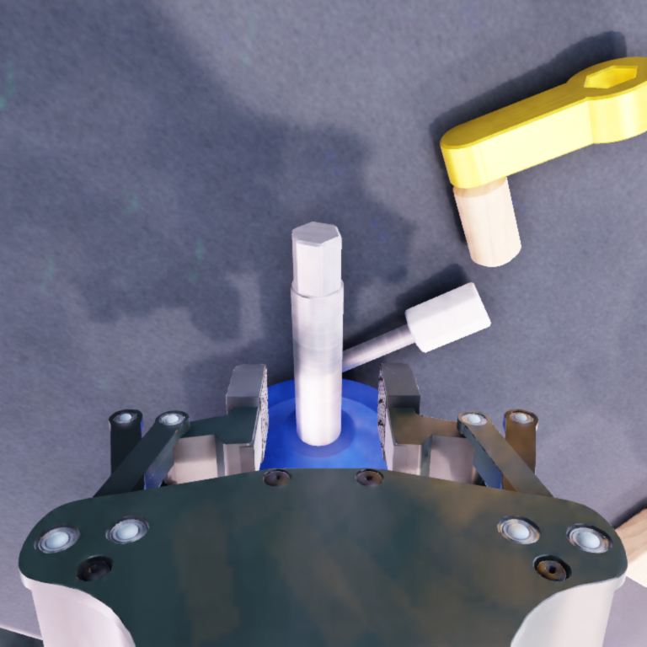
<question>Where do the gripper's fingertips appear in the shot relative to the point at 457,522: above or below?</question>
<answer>Above.</answer>
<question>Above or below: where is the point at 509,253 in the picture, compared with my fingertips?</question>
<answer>Above.</answer>
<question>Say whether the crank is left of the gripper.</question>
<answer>No.</answer>
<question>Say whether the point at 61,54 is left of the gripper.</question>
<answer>Yes.</answer>
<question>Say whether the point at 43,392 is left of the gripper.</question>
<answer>Yes.</answer>
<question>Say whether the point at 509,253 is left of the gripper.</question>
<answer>No.</answer>
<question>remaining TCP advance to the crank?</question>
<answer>1.3 centimetres.</answer>
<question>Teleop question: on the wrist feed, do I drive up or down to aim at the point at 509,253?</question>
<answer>Up.</answer>
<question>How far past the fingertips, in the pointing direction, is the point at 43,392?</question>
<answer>2.1 centimetres.</answer>
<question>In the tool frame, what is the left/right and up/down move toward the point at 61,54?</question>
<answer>Left: 5.8 centimetres / up: 8.3 centimetres.</answer>
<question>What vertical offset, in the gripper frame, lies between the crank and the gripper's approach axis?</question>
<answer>Up: 6.7 centimetres.</answer>
